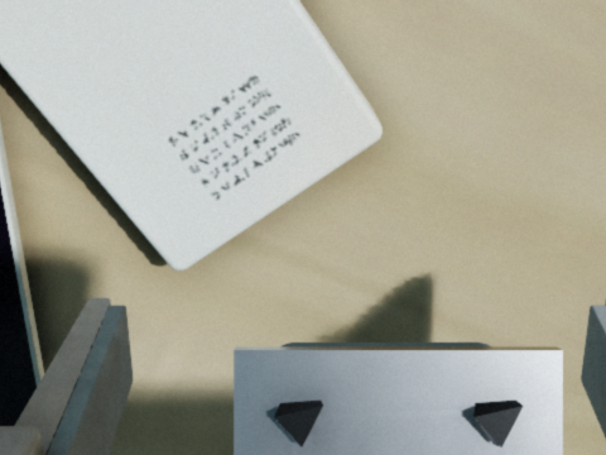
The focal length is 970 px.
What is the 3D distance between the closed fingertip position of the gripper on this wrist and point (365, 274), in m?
0.063

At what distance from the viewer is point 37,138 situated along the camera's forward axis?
0.758 ft

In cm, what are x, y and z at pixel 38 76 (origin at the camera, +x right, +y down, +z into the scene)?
(-5.7, -3.2, 21.0)

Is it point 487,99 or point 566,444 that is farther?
point 566,444

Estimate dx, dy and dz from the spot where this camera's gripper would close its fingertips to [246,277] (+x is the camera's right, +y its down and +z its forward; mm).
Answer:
(-25, -10, 59)

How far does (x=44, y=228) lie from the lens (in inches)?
9.46

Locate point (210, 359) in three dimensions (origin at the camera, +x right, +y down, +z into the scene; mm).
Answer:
(-25, 35, 259)

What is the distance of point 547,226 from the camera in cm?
25.1

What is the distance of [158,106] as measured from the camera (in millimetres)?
214

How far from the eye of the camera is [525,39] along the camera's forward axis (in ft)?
0.758

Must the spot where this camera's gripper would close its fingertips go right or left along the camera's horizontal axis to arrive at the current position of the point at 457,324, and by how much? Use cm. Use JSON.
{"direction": "right", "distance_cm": 3.1}

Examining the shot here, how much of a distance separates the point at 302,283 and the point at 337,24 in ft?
0.222

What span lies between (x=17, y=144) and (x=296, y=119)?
0.221ft

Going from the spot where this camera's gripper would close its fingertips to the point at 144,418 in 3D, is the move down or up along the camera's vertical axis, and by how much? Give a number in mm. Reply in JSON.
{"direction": "down", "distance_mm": 29}

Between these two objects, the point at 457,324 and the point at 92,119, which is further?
the point at 457,324

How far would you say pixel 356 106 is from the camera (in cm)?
21.8

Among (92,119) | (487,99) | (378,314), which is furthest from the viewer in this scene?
(378,314)

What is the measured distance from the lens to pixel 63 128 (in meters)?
0.215

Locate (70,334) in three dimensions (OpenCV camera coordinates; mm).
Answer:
(-42, 19, 177)

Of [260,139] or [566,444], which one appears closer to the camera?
[260,139]

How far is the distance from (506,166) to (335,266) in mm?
51

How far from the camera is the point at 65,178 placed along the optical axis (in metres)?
0.236

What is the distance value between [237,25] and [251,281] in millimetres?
71

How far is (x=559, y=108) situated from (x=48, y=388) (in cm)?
14.2

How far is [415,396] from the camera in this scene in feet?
0.261

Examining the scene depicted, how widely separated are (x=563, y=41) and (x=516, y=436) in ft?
0.560

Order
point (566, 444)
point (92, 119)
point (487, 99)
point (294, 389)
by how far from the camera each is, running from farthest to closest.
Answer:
point (566, 444) > point (487, 99) > point (92, 119) > point (294, 389)
